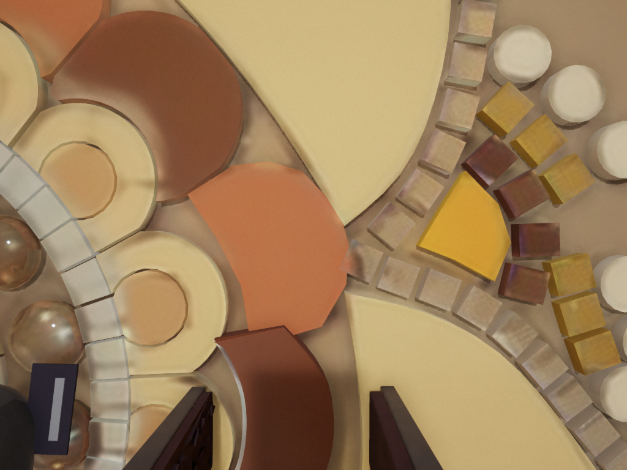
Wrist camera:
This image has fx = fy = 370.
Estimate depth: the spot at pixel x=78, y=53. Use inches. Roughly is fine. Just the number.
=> 4
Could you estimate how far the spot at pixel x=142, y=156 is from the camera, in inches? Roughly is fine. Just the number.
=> 4
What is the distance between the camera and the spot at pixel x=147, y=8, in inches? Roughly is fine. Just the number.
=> 4
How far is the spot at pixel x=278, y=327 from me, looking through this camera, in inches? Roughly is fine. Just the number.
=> 4
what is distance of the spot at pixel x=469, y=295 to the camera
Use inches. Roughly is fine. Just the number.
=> 4
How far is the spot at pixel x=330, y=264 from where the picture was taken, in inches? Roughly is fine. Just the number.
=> 4
